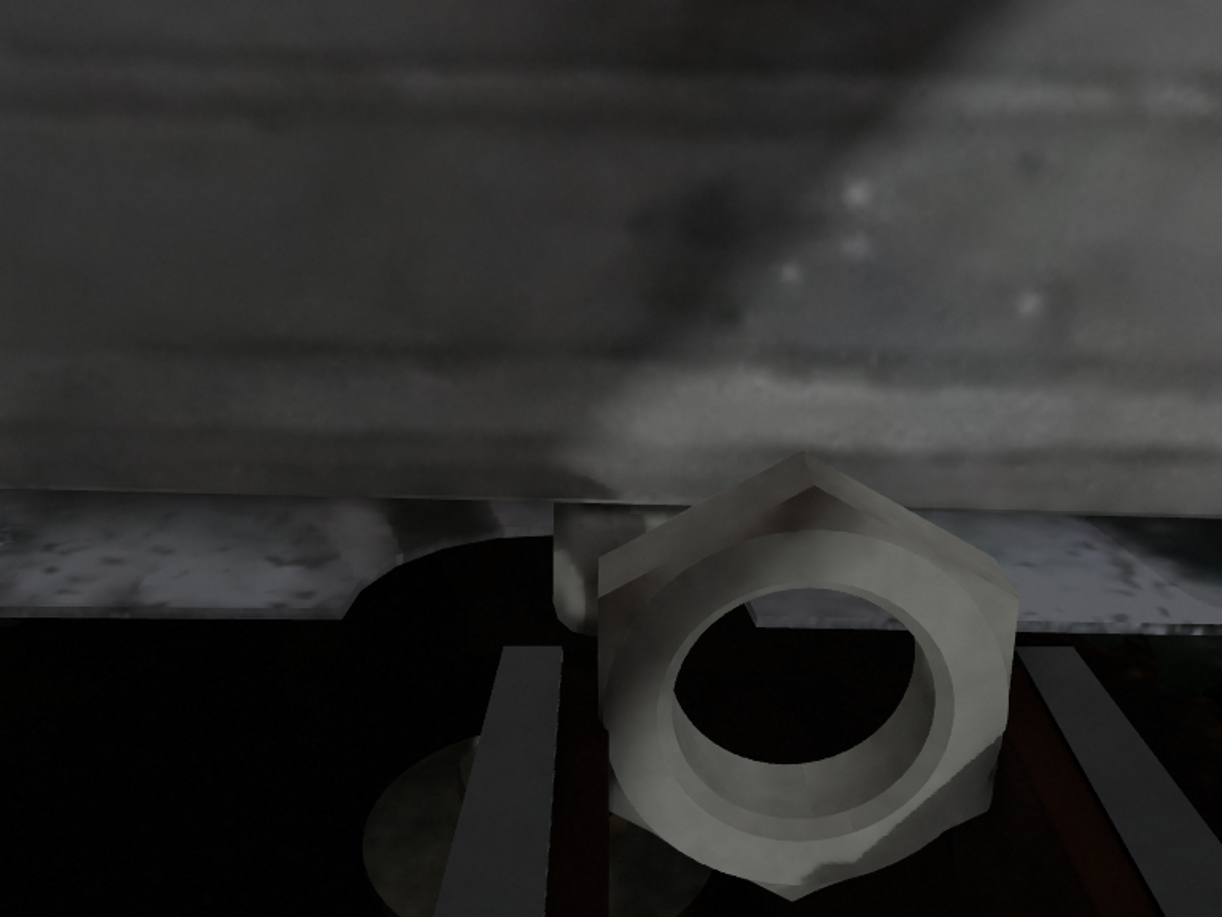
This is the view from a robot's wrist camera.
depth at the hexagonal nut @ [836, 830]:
8.6 cm.
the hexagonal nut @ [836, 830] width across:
2.4 cm.
